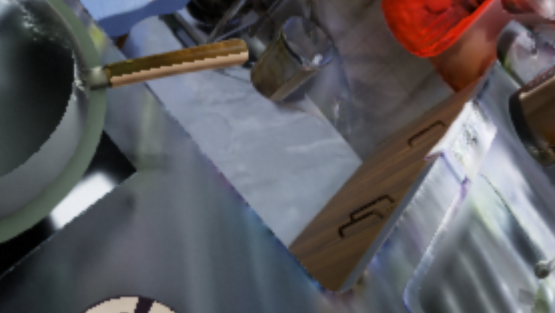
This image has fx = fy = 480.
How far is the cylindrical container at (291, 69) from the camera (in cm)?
199.6
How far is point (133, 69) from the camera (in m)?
0.499
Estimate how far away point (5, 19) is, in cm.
38.7
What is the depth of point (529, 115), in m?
1.299
